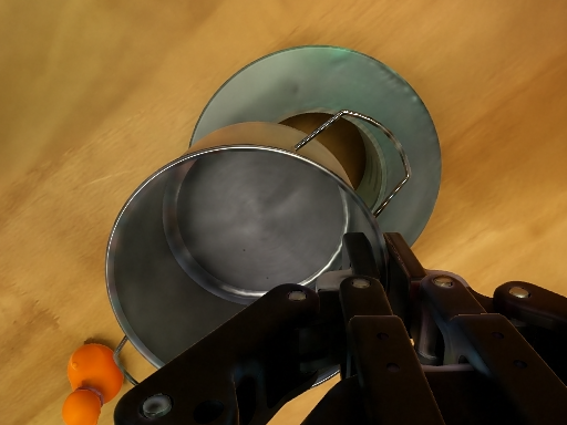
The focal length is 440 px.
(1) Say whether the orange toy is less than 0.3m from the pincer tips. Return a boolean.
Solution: True
